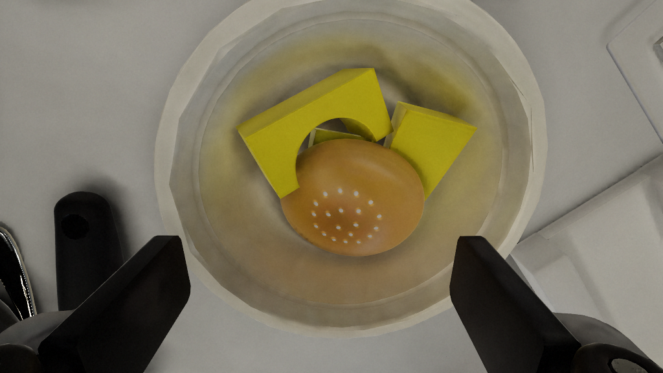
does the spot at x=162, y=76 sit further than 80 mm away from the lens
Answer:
yes
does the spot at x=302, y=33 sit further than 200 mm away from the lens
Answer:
no
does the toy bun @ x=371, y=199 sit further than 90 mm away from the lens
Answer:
yes
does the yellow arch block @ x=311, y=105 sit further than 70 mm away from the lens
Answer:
yes
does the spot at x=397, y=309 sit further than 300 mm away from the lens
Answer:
no
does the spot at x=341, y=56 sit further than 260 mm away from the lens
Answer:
no
